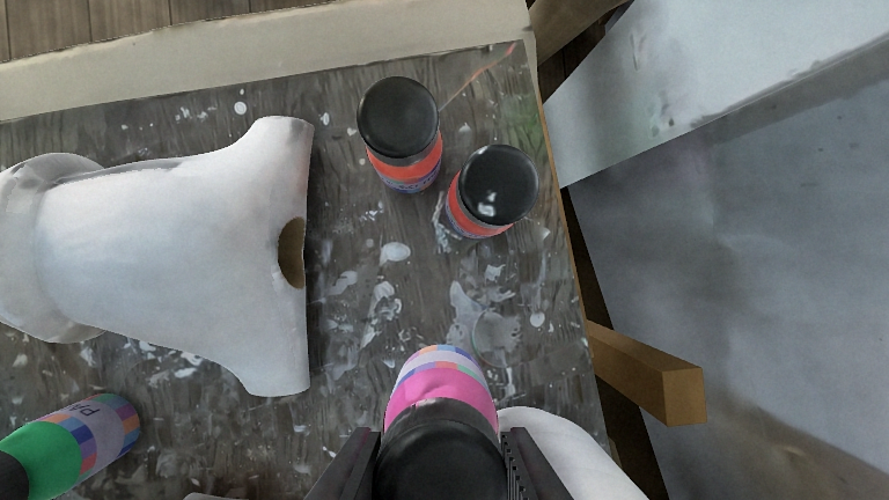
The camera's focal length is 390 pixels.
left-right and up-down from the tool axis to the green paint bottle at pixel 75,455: 0.183m left; 0.038m down.
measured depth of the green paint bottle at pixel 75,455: 0.196m.
